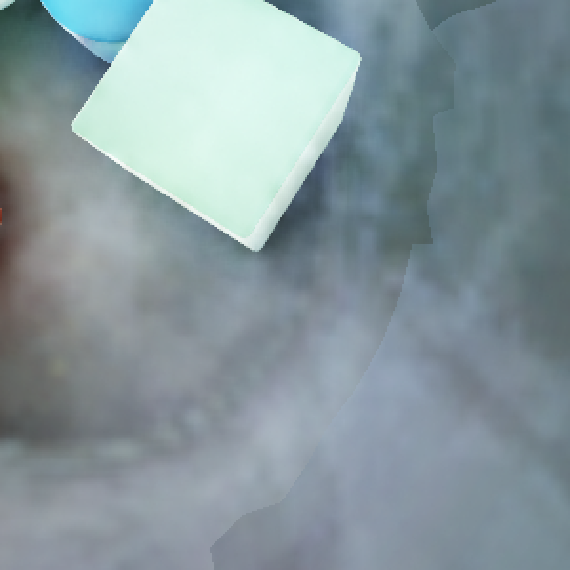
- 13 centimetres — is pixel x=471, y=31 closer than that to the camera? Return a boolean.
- True
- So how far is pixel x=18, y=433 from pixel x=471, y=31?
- 10.7 centimetres.
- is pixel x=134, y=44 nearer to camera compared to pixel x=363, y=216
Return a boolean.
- True
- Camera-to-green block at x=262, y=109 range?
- 7.8 centimetres.
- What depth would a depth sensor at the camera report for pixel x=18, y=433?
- 10.9 centimetres.
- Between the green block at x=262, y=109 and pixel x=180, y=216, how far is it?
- 3.9 centimetres.
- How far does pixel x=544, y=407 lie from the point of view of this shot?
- 7.5 centimetres.
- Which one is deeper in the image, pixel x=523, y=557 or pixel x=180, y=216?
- Pixel x=180, y=216.
